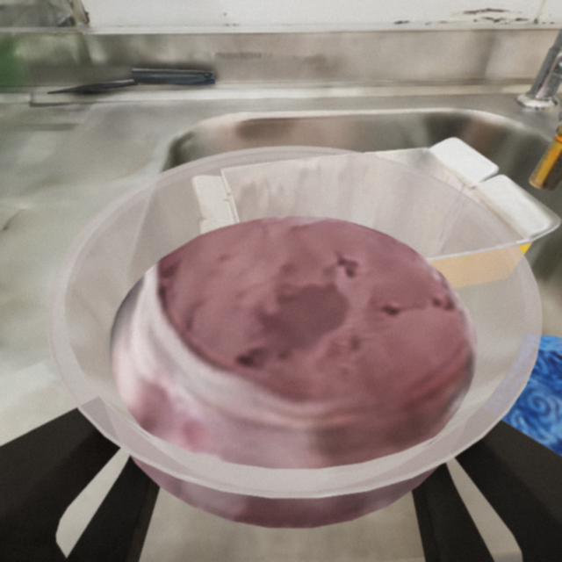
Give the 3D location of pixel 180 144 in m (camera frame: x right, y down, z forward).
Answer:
(-0.111, -0.151, 0.388)

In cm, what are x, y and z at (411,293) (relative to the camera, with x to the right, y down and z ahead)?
(2.9, 0.3, 7.9)

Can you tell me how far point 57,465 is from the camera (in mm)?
58

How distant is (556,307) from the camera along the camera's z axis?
0.360m

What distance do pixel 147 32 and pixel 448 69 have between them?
1.267 ft

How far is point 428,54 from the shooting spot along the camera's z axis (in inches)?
17.93

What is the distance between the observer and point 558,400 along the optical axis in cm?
15.8

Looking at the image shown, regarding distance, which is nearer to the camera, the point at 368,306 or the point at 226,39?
the point at 368,306

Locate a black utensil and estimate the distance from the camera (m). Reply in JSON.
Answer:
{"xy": [190, 80], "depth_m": 0.436}

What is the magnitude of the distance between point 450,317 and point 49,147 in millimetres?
415

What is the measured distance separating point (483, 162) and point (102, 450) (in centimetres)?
31.5

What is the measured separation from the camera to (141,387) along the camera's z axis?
2.47 inches

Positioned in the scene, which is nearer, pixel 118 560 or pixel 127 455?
pixel 118 560

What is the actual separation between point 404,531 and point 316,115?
0.419 m

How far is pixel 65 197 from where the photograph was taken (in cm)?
29.4

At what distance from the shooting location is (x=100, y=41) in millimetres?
420

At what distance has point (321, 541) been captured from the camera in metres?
0.135
